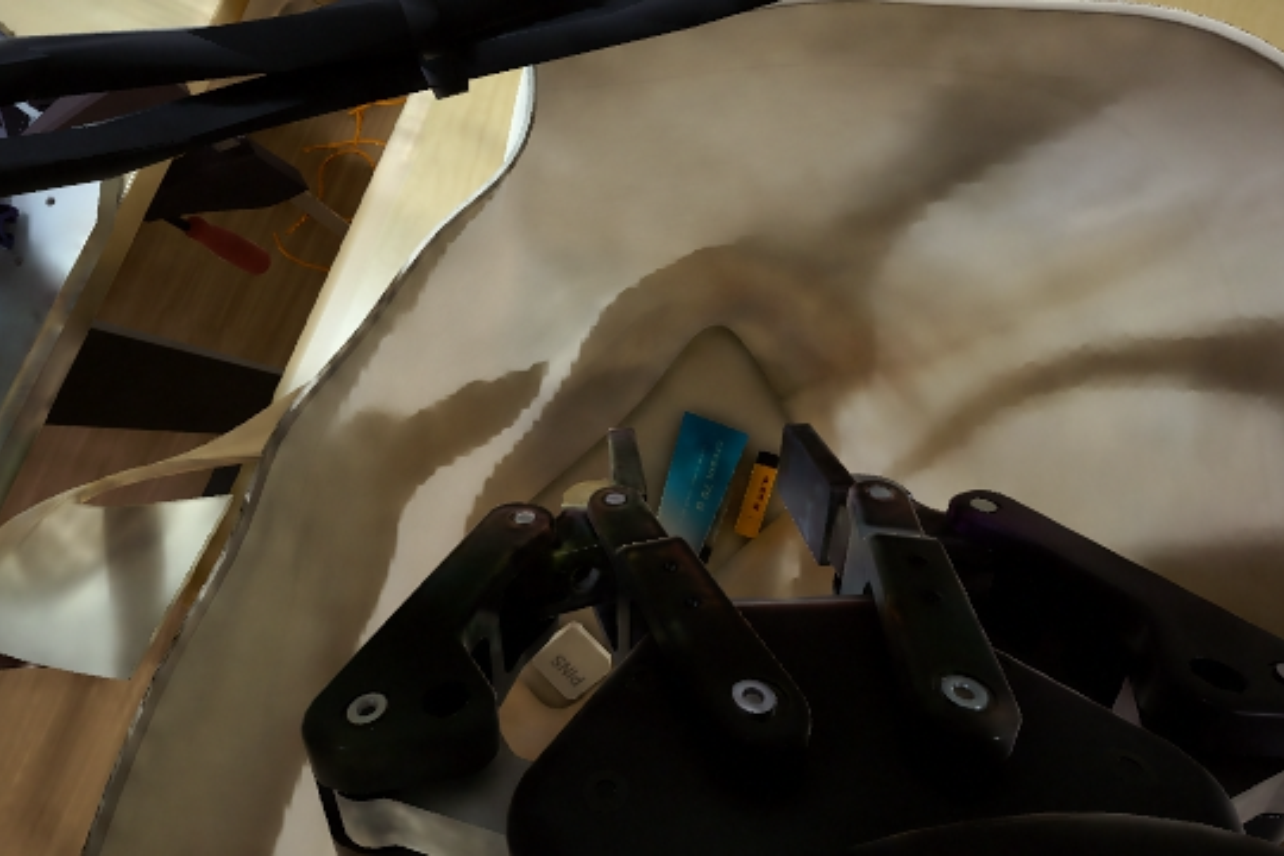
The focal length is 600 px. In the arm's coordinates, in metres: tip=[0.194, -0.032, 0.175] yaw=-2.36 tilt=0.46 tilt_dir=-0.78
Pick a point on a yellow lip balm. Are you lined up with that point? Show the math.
Yellow lip balm: at (764, 474)
Where the gripper would land: (641, 456)
Offset right in the image ≈ 0.086 m
Offset up in the image ≈ -0.015 m
Image right, in the arm's axes = (cos(yaw), sin(yaw)) = (cos(-2.36), sin(-2.36)) = (-0.710, -0.704)
Image up, in the arm's axes = (-sin(yaw), cos(yaw)) = (0.704, -0.710)
Move = offset right × image right + offset up × image up = 0.086 × (-0.710, -0.704) + (-0.015) × (0.704, -0.710) = (-0.072, -0.050) m
Target = tip + move = (0.194, -0.032) + (-0.072, -0.050) = (0.122, -0.082) m
Distance to move = √((-0.072)² + (-0.050)²) = 0.088 m
Lined up (within 0.02 m)? 0.088 ≥ 0.02, so no
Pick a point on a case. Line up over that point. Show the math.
Case: at (562, 669)
Where the gripper would land: (641, 456)
Offset right in the image ≈ -0.060 m
Offset up in the image ≈ -0.144 m
Image right, in the arm's axes = (cos(yaw), sin(yaw)) = (cos(-2.36), sin(-2.36)) = (-0.710, -0.704)
Image up, in the arm's axes = (-sin(yaw), cos(yaw)) = (0.704, -0.710)
Move = offset right × image right + offset up × image up = -0.060 × (-0.710, -0.704) + (-0.144) × (0.704, -0.710) = (-0.059, 0.144) m
Target = tip + move = (0.194, -0.032) + (-0.059, 0.144) = (0.135, 0.112) m
Distance to move = √((-0.059)² + 0.144²) = 0.156 m
Already lined up (within 0.02 m)? 0.156 ≥ 0.02, so no
